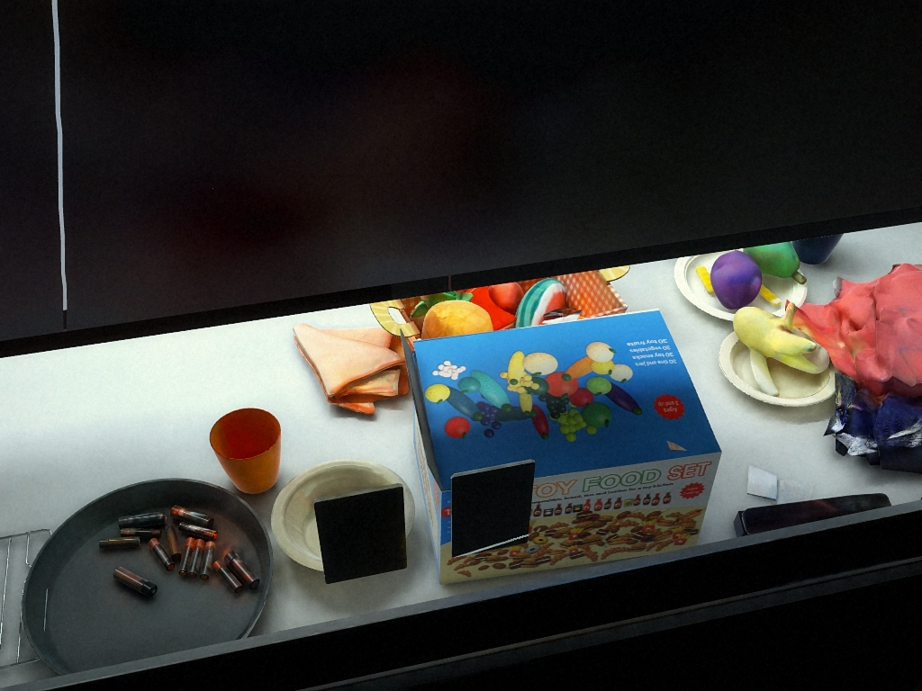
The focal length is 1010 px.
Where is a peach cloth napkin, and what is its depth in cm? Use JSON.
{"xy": [378, 370], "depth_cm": 126.2}
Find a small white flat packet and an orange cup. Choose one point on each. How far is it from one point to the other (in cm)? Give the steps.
Small white flat packet: at (755, 482), depth ≈ 117.4 cm
Orange cup: at (251, 436), depth ≈ 117.4 cm
Gap across the image ≈ 58.9 cm
Depth gap = 117.4 - 117.4 = 0.0 cm
Distance = √(gap across the image² + depth gap²) = √(58.9² + 0.0²) = 58.9 cm
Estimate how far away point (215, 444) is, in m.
1.134
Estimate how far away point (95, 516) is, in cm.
111.4
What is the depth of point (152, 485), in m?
1.129
